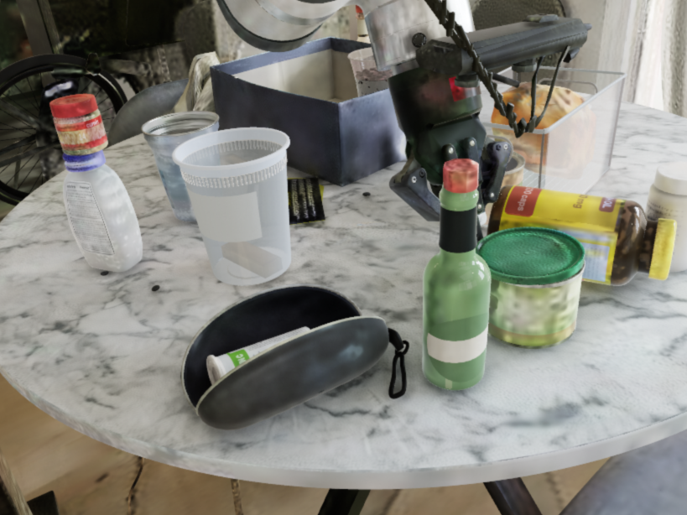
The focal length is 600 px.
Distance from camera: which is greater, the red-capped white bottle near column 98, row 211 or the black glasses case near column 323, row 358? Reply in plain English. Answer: It's the red-capped white bottle.
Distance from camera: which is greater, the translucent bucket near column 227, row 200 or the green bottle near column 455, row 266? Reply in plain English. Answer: It's the translucent bucket.
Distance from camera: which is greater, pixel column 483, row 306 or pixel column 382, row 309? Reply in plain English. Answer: It's pixel column 382, row 309.
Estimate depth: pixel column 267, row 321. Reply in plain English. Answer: The camera is 20.5 inches from pixel column 267, row 321.
